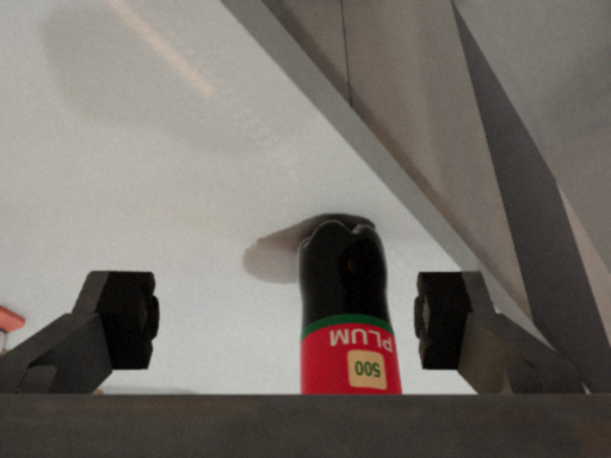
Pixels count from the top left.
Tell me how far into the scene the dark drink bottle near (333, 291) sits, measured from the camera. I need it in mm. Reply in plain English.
The camera is 435 millimetres from the dark drink bottle near (333, 291).

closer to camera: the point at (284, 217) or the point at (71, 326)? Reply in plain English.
The point at (71, 326) is closest.

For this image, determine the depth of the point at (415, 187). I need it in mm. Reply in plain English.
511 millimetres from the camera.

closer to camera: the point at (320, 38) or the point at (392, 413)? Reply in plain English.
Looks like the point at (392, 413).

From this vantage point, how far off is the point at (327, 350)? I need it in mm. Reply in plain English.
It's roughly 410 millimetres from the lens.

